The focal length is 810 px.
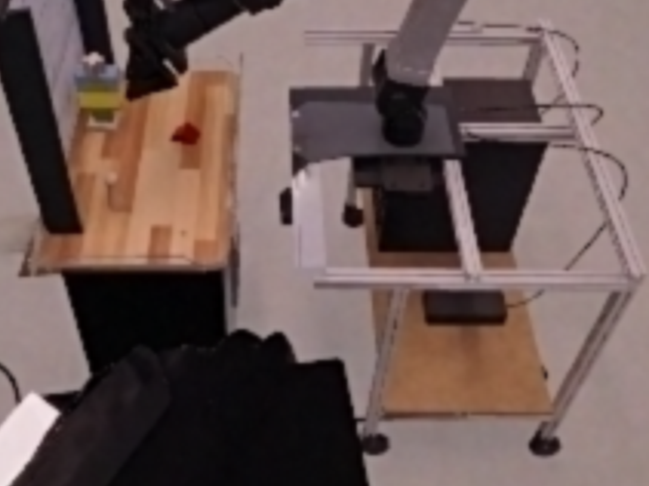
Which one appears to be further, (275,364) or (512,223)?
(512,223)

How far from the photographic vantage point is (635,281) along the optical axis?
1093 mm

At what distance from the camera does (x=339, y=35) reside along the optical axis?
4.554 feet

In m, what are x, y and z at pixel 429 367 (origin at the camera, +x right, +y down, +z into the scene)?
(0.175, 0.207, 1.409)

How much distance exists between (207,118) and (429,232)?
0.493 metres

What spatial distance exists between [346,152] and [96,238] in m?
0.370

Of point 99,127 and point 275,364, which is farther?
point 99,127

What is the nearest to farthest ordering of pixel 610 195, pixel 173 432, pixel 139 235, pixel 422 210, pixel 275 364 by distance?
pixel 173 432 → pixel 275 364 → pixel 139 235 → pixel 610 195 → pixel 422 210

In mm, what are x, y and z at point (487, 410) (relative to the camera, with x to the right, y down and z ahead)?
(262, 268, 1367)

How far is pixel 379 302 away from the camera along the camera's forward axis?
4.867 feet

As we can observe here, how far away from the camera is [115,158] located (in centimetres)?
116.9

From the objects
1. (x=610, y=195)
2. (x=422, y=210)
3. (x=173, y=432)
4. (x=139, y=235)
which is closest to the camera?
(x=173, y=432)

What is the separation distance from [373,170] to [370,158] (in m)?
0.025

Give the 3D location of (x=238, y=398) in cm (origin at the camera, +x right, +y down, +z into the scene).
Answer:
(-10.3, 18.2, 97.2)

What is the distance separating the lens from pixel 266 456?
960 millimetres

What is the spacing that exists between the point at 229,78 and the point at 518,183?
1.722 ft

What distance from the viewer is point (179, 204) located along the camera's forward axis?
3.677 feet

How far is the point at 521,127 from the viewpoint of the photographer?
127.0cm

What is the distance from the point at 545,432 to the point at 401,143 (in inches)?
23.21

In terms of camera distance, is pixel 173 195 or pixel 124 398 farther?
pixel 173 195

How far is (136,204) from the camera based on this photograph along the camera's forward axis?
3.663ft

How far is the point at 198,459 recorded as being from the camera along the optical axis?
92.3 cm

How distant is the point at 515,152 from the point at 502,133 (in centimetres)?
10.1
